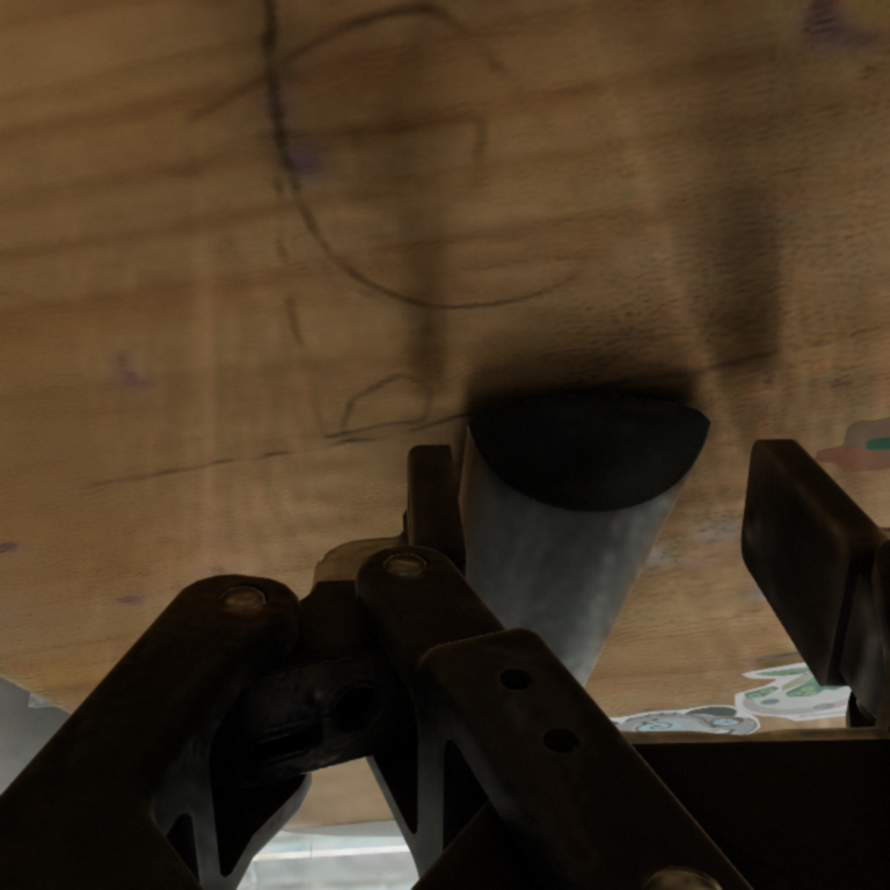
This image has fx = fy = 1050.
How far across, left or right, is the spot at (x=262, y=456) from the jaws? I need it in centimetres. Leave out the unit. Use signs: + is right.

-5.5

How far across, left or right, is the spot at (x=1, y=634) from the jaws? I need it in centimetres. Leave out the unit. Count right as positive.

-12.4

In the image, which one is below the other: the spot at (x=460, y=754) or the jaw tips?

the spot at (x=460, y=754)

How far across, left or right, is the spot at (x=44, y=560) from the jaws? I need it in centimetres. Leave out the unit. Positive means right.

-10.2

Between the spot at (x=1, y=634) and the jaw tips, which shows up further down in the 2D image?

the spot at (x=1, y=634)

